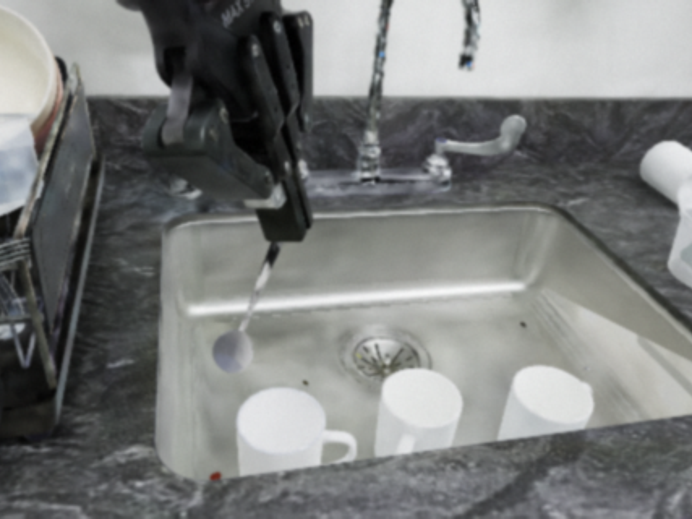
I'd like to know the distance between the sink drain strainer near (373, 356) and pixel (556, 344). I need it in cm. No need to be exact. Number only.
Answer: 24
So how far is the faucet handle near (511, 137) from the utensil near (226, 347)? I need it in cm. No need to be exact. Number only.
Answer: 54
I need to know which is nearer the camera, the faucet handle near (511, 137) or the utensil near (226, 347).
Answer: utensil
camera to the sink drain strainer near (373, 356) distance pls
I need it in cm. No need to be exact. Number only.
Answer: 79
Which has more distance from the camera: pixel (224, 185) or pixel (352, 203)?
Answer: pixel (352, 203)
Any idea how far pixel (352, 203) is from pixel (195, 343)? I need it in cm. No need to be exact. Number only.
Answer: 27
